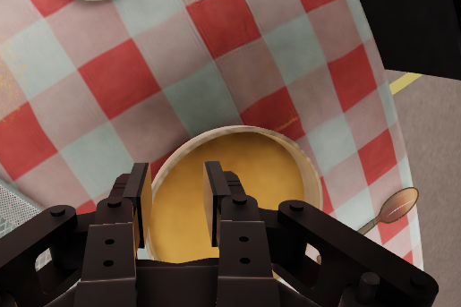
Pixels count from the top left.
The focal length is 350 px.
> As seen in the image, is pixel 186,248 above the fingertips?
No.
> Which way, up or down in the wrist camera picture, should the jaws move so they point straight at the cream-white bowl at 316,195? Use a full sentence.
For the jaws to point directly at the cream-white bowl at 316,195, the camera frame direction is down.
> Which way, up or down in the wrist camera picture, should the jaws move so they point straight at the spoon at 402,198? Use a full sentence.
For the jaws to point directly at the spoon at 402,198, the camera frame direction is down.
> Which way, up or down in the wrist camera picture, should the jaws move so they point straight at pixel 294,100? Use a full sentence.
For the jaws to point directly at pixel 294,100, the camera frame direction is up.
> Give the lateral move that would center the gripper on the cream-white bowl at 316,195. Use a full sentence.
The sideways correction needed to align the end effector with the cream-white bowl at 316,195 is 91 mm to the right.
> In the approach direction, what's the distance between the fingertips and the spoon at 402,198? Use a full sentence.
The spoon at 402,198 lies ahead of the gripper tips, along the gripper axis, by 127 mm.
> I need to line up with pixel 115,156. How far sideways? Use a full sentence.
Seen from the wrist camera, pixel 115,156 is offset from the fingertips by 42 mm to the left.
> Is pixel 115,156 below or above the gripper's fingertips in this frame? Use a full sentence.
Pixel 115,156 appears above the gripper's fingertips in the frame.
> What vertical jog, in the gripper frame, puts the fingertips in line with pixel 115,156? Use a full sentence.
In the gripper's own frame, the vertical correction needed to align with pixel 115,156 is 16 mm down.
